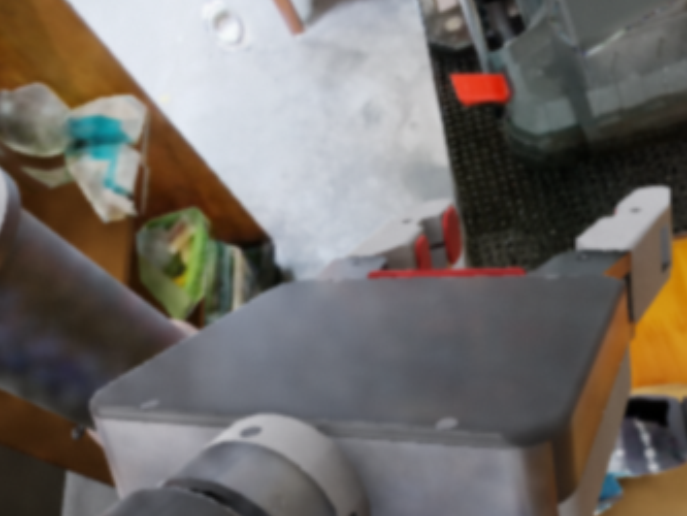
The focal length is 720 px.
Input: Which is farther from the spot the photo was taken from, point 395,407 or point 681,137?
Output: Point 681,137 is deeper.
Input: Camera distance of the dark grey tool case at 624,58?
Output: Looks like 20.7 inches.
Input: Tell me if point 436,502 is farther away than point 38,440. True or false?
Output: false
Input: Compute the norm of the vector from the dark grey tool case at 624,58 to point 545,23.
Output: Best guess: 2.8 inches.
